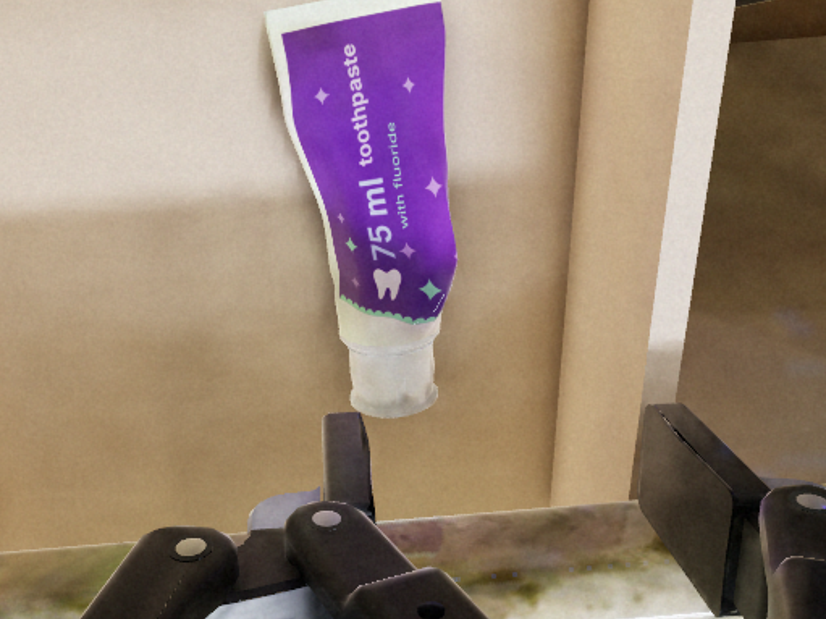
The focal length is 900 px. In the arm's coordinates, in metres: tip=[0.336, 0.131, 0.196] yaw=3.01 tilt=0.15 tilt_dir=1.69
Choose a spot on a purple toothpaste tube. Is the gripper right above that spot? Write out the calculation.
Purple toothpaste tube: pixel (361, 54)
Spot straight below the gripper: (408, 229)
Error right in the image ≈ -0.013 m
Error up in the image ≈ 0.049 m
Image right, in the arm's axes = (cos(yaw), sin(yaw)) = (cos(3.01), sin(3.01)) = (-0.991, 0.131)
Image up, in the arm's axes = (-sin(yaw), cos(yaw)) = (-0.131, -0.991)
Move = error right × image right + error up × image up = -0.013 × (-0.991, 0.131) + 0.049 × (-0.131, -0.991) = (0.006, -0.050) m
Goal = tip + move = (0.336, 0.131) + (0.006, -0.050) = (0.342, 0.081) m
Length of the move = √(0.006² + (-0.050)²) = 0.050 m
Lined up (within 0.02 m)? 0.050 ≥ 0.02, so no
